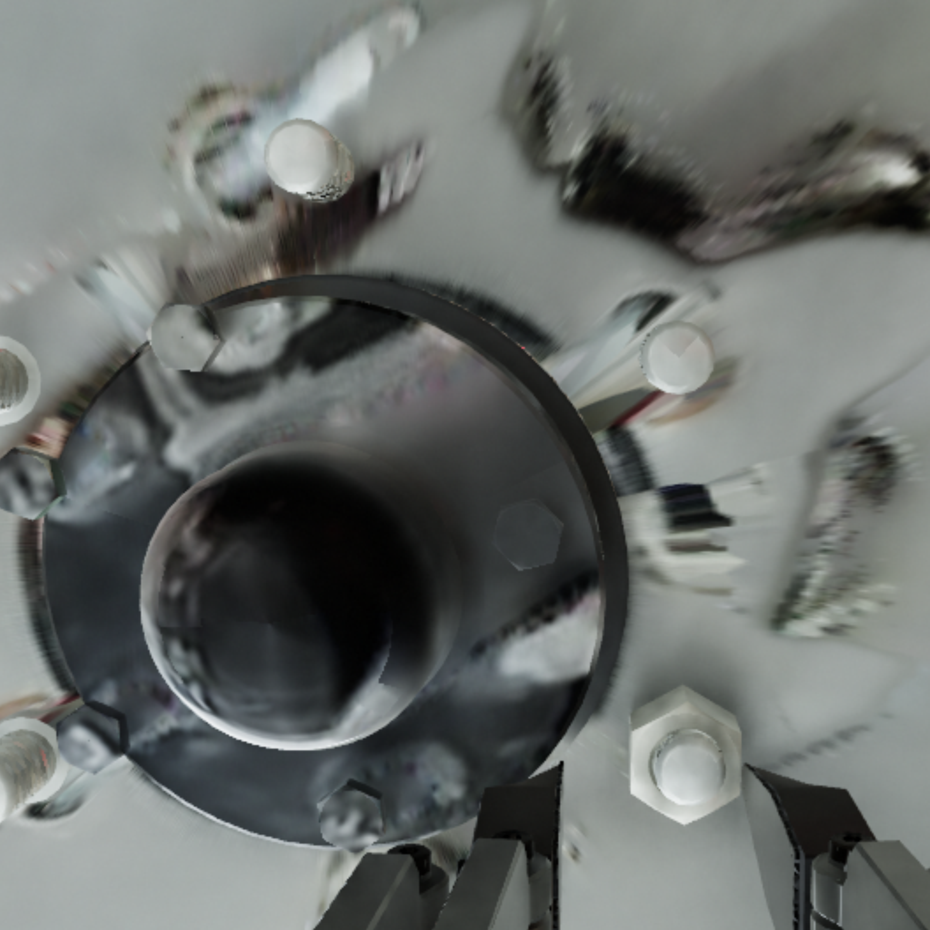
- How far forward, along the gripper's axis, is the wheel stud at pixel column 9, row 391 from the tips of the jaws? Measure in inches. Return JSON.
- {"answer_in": 0.4}
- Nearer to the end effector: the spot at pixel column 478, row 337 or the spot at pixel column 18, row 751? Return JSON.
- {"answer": "spot at pixel column 478, row 337"}
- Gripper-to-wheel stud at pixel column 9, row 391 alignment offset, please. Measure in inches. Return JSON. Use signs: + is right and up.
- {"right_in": -4.6, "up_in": 2.7}
